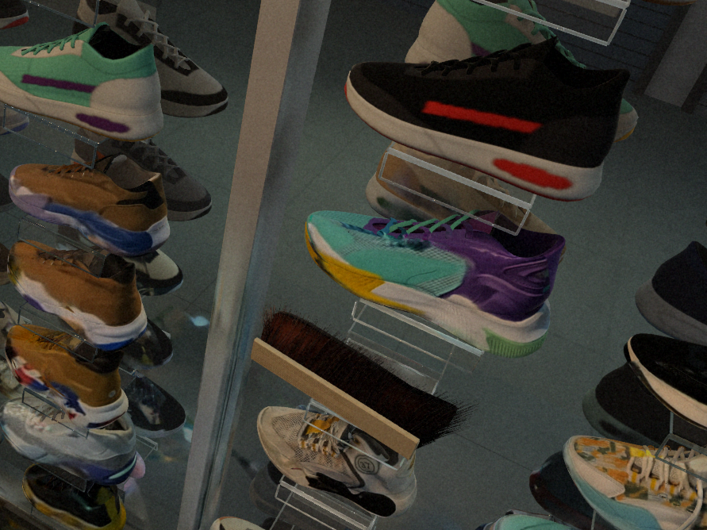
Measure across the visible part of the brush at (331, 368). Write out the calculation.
True size ~ 23.4 cm
Opposite edges: (263, 328), (443, 436)
Apparent size = sqrt((443 - 263)**2 + (436 - 328)**2) = 210 px
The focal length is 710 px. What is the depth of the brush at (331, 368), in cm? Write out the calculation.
Distance from the camera = focal length * true size / apparent size = 710 * 23.4 / 210 = 79.1 cm
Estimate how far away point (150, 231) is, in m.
0.886
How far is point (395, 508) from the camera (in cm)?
87.9
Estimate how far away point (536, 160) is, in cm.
56.7
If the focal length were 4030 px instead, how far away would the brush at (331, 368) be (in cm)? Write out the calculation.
Distance from the camera = focal length * true size / apparent size = 4030 * 23.4 / 210 = 449.1 cm
